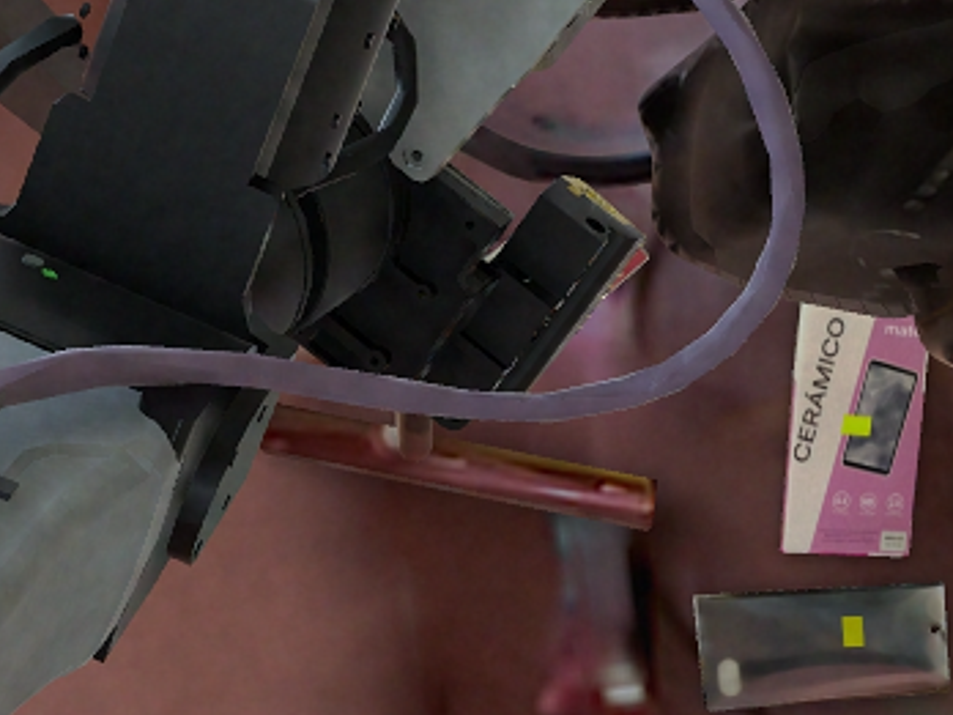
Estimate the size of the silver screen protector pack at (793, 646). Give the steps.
Physical size ≈ 17.5 cm
Endpoints: (698, 653), (947, 637)
Size in the image = sqrt((947 - 698)^2 + (653 - 637)^2) = 250 px
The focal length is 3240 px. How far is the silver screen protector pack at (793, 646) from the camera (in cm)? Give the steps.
Depth = focal length * physical size / size in the image = 3240 * 17.5 / 250 = 226.8 cm
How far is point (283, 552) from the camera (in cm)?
224.2
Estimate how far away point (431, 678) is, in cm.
224.8
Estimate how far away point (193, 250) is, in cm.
66.9
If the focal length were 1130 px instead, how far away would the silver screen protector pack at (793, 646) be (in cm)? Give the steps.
Depth = focal length * physical size / size in the image = 1130 * 17.5 / 250 = 79.1 cm
